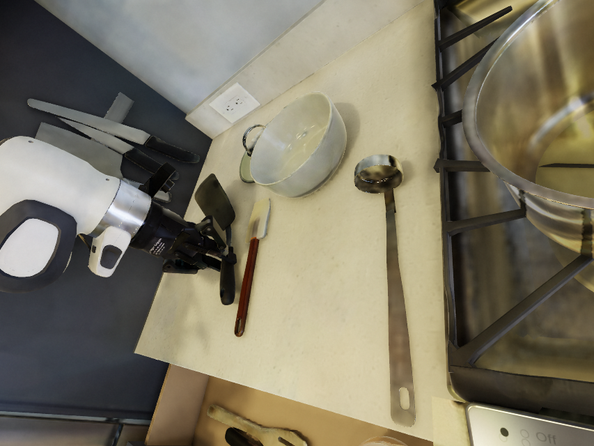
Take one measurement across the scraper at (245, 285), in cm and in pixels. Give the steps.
Real size ≈ 25.2 cm
Edge pixels: (235, 335), (263, 198)
Size in the image = √((263 − 235)² + (335 − 198)²) = 140 px
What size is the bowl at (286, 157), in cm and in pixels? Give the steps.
Real size ≈ 16.1 cm
Edge pixels: (269, 190), (334, 104)
Size in the image = √((334 − 269)² + (190 − 104)²) = 108 px
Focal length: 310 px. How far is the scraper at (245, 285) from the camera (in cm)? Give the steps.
Distance = focal length × real size ÷ size in the image = 310 × 25.2 ÷ 140 = 55.8 cm
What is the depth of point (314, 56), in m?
0.646
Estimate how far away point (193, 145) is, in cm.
90.6
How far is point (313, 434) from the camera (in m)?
0.519
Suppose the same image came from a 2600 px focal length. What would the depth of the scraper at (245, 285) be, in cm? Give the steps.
Distance = focal length × real size ÷ size in the image = 2600 × 25.2 ÷ 140 = 468.0 cm
